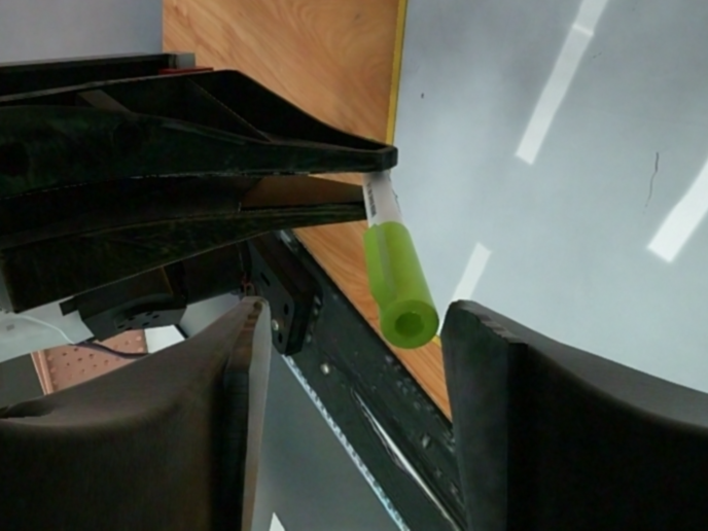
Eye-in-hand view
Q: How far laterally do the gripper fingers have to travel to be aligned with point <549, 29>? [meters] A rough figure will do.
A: right 0.09
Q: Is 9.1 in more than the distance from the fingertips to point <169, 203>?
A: Yep.
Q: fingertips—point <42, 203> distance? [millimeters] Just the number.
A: 115
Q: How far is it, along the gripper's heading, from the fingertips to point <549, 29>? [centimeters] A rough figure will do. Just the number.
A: 16
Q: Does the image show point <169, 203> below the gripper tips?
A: Nope.
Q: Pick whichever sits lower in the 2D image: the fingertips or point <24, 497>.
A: Point <24, 497>.
